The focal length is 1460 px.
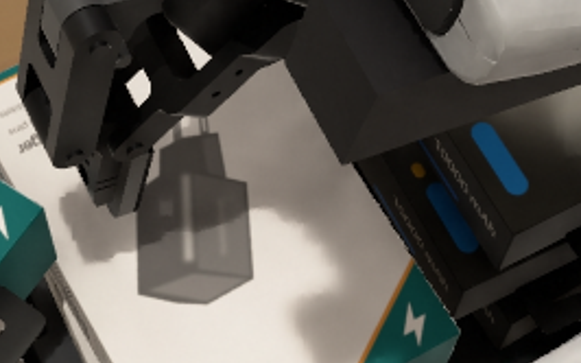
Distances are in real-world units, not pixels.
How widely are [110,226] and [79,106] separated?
0.106 metres

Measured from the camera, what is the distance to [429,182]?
1.538ft

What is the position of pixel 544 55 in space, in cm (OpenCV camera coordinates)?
(4.5, -2.2, 25.8)

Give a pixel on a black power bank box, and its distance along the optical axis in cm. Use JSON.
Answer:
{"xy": [505, 318], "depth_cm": 48.2}

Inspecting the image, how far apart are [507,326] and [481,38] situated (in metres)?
0.245

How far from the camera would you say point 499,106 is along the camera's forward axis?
0.970 feet

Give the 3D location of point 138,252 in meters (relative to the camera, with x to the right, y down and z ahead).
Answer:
(-0.047, 0.022, 0.451)

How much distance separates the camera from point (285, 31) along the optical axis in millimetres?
355

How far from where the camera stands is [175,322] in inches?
17.40

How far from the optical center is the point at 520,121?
447mm

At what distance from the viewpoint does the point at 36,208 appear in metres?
0.416

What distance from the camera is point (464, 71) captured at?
261mm

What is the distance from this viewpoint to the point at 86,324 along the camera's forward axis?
1.486 feet
